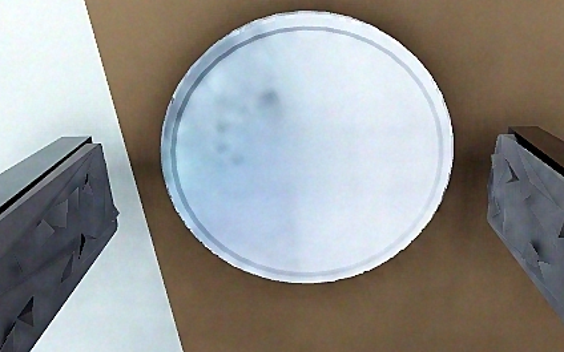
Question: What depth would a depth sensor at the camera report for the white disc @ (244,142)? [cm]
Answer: Looks like 7.6 cm.

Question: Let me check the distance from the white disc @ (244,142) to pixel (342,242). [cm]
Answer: Straight line: 2.6 cm.

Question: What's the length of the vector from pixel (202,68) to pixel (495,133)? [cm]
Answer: 5.3 cm or so.

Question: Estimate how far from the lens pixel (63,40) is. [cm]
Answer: I'd estimate 7.6 cm.

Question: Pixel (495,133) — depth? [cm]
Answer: Maybe 8.0 cm.

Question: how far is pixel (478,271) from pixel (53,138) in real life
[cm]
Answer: Somewhere around 8.7 cm.

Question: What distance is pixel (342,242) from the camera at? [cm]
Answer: 8.3 cm or so.

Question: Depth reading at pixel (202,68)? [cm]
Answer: Roughly 7.0 cm from the viewpoint.

